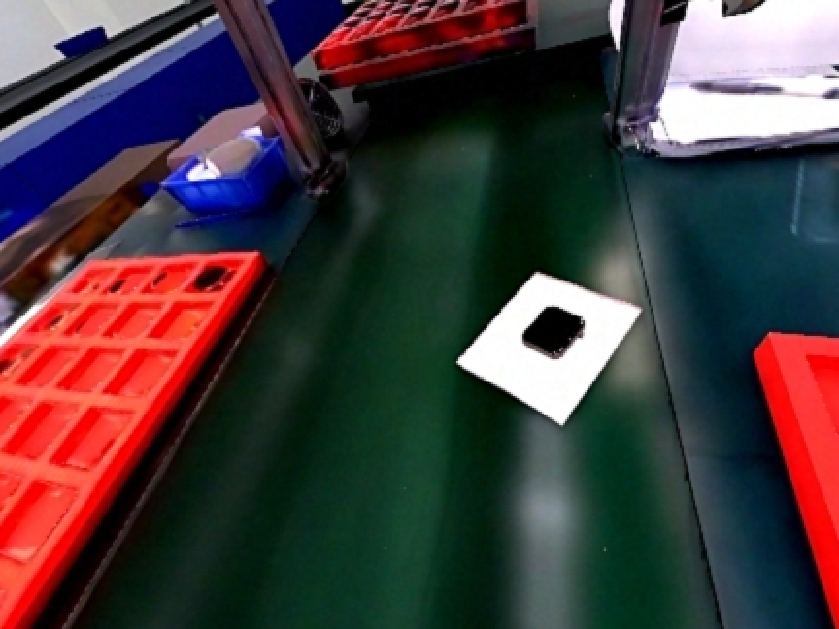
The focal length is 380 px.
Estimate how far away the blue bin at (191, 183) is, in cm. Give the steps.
Physical span ≈ 18.5 cm
Edges: (179, 202), (285, 154)
Span in the image = √((285 - 179)² + (202 - 154)²) = 116 px
Distance = focal length · physical span / span in the image = 380 · 18.5 / 116 = 60.6 cm
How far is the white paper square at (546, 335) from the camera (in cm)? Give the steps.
Physical span ≈ 9.3 cm
Edges: (505, 306), (599, 371)
Span in the image = √((599 - 505)² + (371 - 306)²) = 114 px
Distance = focal length · physical span / span in the image = 380 · 9.3 / 114 = 31.0 cm
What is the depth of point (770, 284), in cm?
28.2
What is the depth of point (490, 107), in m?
0.61
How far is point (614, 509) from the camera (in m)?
0.22
